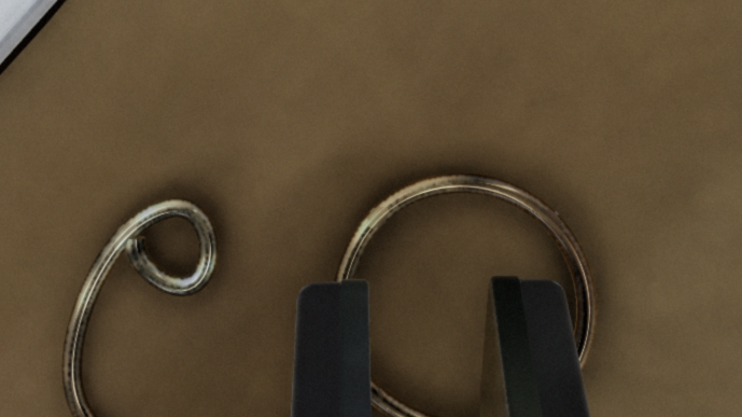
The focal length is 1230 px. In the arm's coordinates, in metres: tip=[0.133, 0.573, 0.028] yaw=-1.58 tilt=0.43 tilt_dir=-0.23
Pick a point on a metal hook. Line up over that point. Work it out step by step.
Metal hook: pixel (186, 209)
Where the gripper would land: (387, 274)
Offset right in the picture ≈ -0.025 m
Offset up in the picture ≈ 0.010 m
Picture right, in the arm's axes = (cos(yaw), sin(yaw)) = (cos(-1.58), sin(-1.58)) = (-0.009, -1.000)
Picture up, in the arm's axes = (-sin(yaw), cos(yaw)) = (1.000, -0.009)
Move = offset right * picture right + offset up * picture up = -0.025 * (-0.009, -1.000) + 0.010 * (1.000, -0.009) = (0.010, 0.025) m
Goal = tip + move = (0.133, 0.573) + (0.010, 0.025) = (0.143, 0.598) m
Length of the move = sqrt(0.010^2 + 0.025^2) = 0.027 m
Already lined up (within 0.02 m)? 0.027 >= 0.02, so no
